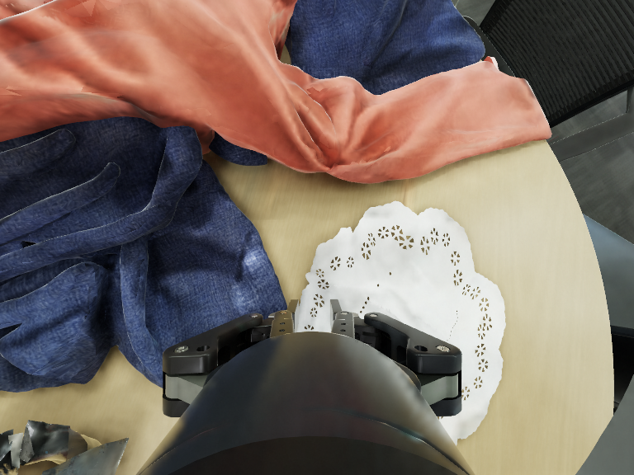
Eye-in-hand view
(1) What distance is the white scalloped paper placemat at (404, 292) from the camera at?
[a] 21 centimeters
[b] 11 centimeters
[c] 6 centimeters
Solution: [a]
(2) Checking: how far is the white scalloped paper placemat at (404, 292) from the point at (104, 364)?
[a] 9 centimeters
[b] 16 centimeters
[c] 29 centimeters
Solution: [c]
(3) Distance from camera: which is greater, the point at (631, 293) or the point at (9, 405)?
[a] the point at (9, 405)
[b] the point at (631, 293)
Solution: [b]
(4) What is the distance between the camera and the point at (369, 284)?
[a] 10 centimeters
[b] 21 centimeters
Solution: [b]
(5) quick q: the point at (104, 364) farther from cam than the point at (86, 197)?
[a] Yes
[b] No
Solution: [a]
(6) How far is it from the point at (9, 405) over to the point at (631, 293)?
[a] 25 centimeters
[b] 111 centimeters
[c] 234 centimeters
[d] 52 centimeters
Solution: [b]
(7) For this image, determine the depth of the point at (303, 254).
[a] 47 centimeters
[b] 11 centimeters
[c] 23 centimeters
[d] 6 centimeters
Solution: [c]
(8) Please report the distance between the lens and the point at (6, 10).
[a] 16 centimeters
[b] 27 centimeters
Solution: [a]
